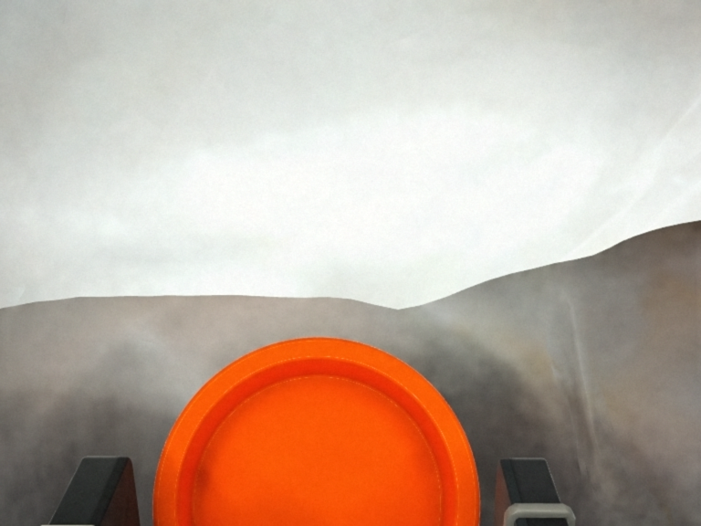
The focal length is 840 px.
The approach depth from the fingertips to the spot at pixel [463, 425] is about 5.6 centimetres.
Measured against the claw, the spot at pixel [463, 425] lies right.
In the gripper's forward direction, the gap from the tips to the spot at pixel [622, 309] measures 7.0 centimetres.
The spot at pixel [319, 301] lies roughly 7.4 centimetres from the fingertips.
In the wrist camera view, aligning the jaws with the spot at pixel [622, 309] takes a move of 6.8 centimetres to the right and 0.0 centimetres up.
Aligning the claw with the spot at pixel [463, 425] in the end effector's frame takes 3.1 centimetres to the right and 2.2 centimetres down.
